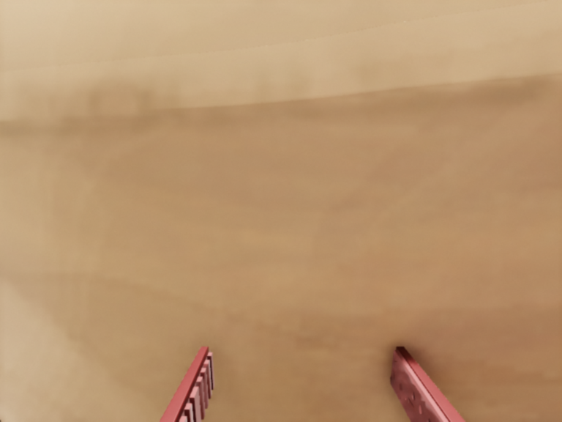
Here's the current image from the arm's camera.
(1) I wonder if the spot at column 292, row 121 is further away from the camera than the spot at column 105, row 347. Write 1 for yes and 0 for no.
Solution: 0
(2) Camera distance of the spot at column 31, row 371? Use inches. Roughly is fine. Use a full sentence.
Solution: The depth of the spot at column 31, row 371 is 6 inches.
(3) Where along the depth axis is the spot at column 323, row 382, counting from the camera? Use inches. Roughly is fine. Use a full sentence.
Solution: The picture puts the spot at column 323, row 382 at a depth of 4 inches.
(4) Is the separation between the spot at column 548, row 116 and the camera under 2 inches? Write 1 for yes and 0 for no.
Solution: 0
(5) What's the camera depth reading for the spot at column 338, row 258? Use inches. Roughly is fine. Use a full sentence.
Solution: The z-distance from the camera to the spot at column 338, row 258 is 4 inches.
(6) How far away from the viewer does the spot at column 164, row 286 sit? Use inches. Roughly is fine. Use a full sentence.
Solution: From the viewpoint of this photo, the spot at column 164, row 286 is 5 inches away.
